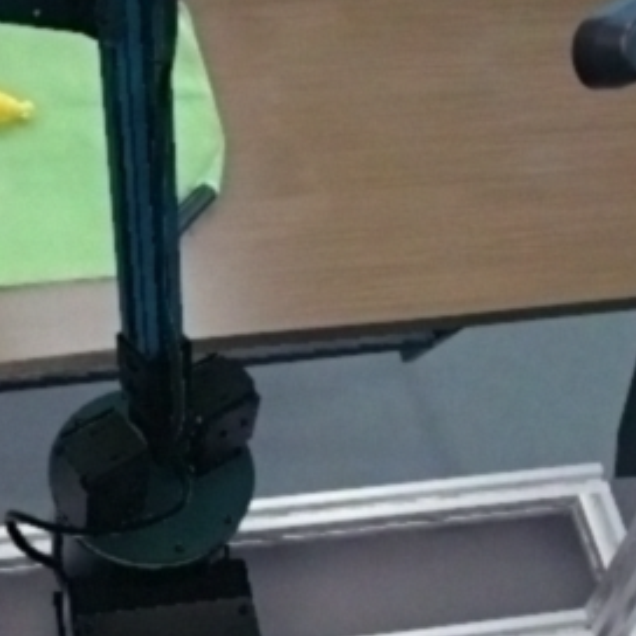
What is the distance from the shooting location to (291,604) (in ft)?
2.842

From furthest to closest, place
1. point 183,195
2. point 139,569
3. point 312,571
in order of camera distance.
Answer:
1. point 183,195
2. point 312,571
3. point 139,569

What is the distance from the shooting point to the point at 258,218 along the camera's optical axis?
3.258ft

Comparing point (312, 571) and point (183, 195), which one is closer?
point (312, 571)

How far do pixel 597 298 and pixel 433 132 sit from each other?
165 mm

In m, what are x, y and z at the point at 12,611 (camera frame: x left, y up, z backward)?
(0.161, -0.154, -0.838)

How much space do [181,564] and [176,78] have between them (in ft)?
1.360

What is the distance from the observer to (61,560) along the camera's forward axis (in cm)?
80.5

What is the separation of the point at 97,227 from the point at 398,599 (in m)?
0.287

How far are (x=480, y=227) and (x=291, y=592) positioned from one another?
27.9cm

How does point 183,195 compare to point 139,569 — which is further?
point 183,195

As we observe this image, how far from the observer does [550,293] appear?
98.9 centimetres

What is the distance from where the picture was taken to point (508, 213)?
1.029 metres

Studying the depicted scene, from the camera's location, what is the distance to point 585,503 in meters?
0.907

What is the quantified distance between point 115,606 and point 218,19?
0.491m

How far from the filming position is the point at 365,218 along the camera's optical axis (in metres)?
1.007

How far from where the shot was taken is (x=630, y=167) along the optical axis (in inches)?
42.29

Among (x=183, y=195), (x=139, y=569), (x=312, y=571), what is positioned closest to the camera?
(x=139, y=569)

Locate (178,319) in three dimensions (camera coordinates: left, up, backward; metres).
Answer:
(0.060, -0.001, -0.690)

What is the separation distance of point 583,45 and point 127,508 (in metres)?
0.296

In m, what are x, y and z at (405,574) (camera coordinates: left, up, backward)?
(-0.049, -0.142, -0.890)

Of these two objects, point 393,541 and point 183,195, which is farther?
point 183,195

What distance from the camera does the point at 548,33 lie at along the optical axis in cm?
115.2
